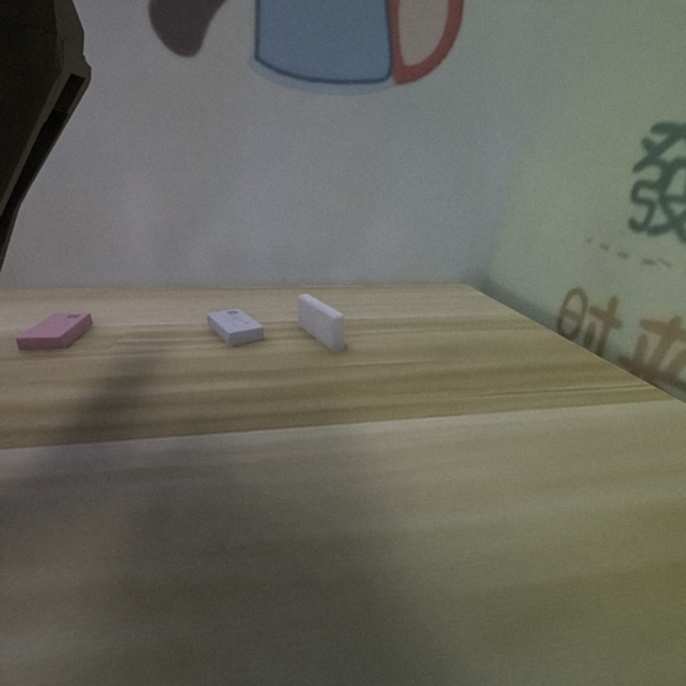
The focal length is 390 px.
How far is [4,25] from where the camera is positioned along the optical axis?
0.07m

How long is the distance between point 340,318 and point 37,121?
172mm

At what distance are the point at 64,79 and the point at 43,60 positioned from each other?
1.2 centimetres

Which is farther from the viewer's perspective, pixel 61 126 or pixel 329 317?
pixel 329 317

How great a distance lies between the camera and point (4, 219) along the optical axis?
4.33 inches

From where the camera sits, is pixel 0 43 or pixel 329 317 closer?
pixel 0 43

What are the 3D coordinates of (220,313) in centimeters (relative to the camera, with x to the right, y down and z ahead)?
(-8.5, -2.1, 27.5)

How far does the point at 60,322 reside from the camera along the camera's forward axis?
0.25 meters

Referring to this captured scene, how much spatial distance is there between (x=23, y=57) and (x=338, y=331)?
0.18 m

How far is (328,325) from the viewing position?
241 mm

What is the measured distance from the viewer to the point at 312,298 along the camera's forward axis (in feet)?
0.87

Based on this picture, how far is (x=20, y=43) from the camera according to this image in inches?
2.64

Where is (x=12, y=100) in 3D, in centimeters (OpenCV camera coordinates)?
(-6.0, -4.4, 7.2)

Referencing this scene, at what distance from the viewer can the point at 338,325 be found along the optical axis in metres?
0.24

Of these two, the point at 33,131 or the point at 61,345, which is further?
the point at 61,345

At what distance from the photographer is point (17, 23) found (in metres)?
0.07
